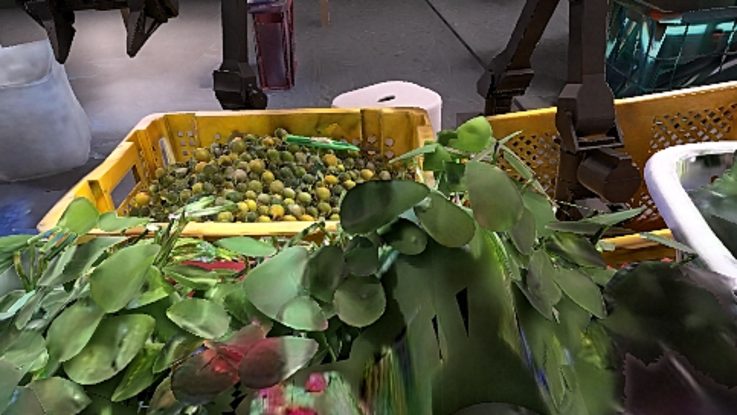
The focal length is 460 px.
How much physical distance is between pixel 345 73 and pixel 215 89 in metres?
1.12

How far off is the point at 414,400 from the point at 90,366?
0.19 m

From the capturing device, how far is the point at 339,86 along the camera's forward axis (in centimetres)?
181.1

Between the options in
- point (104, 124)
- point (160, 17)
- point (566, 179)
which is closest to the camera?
point (160, 17)

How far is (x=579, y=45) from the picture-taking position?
2.201 feet

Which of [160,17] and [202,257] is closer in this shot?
[202,257]

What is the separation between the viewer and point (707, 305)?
11.87 inches

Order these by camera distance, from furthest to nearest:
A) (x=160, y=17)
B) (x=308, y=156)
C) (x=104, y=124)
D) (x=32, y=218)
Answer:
(x=104, y=124) > (x=32, y=218) > (x=308, y=156) > (x=160, y=17)

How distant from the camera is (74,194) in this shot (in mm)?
623

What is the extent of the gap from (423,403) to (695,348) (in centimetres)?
16.9

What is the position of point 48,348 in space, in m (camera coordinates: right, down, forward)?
(-0.188, 0.082, 0.260)

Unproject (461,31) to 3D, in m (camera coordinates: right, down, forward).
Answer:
(0.472, -0.914, 2.371)

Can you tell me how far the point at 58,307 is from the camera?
1.065ft

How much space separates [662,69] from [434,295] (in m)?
1.35

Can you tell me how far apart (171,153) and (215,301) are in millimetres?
661

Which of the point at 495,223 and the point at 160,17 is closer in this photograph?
the point at 495,223

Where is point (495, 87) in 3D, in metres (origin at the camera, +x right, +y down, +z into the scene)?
(0.248, -0.239, 0.918)

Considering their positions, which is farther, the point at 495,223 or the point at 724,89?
the point at 724,89

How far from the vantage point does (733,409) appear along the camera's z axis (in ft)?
0.88

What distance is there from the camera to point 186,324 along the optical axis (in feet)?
0.92

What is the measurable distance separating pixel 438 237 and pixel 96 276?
209 mm

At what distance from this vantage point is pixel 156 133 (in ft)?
2.75

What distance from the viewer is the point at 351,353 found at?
28.0cm
